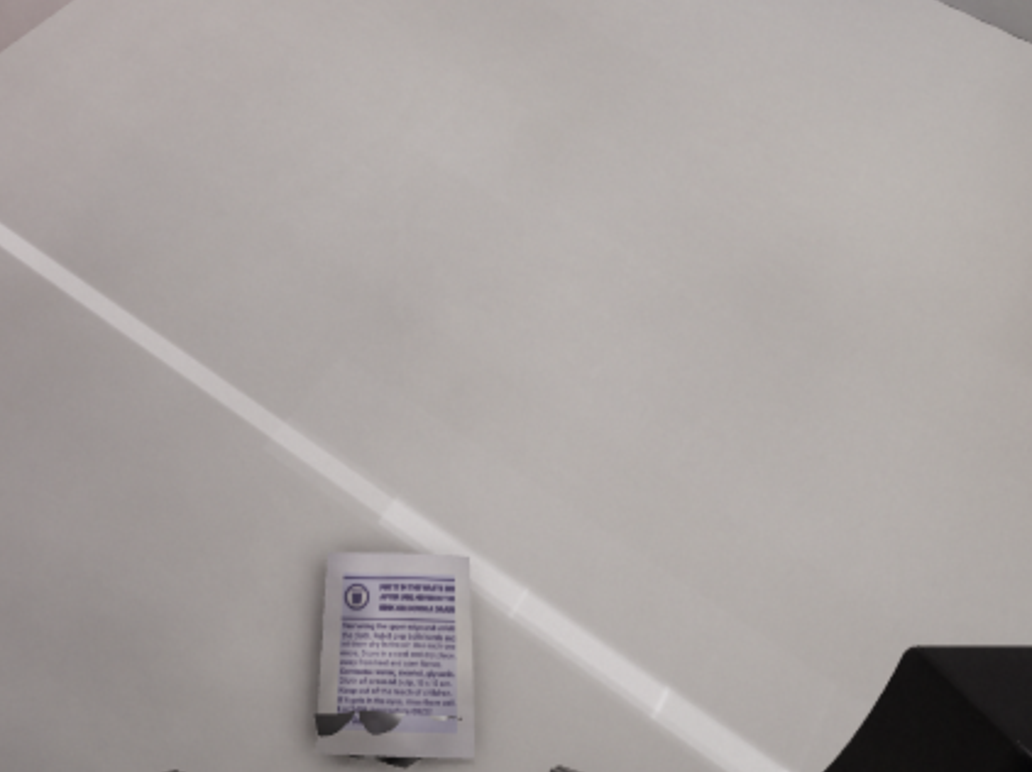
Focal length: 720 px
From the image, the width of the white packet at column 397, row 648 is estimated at 4.4 centimeters.
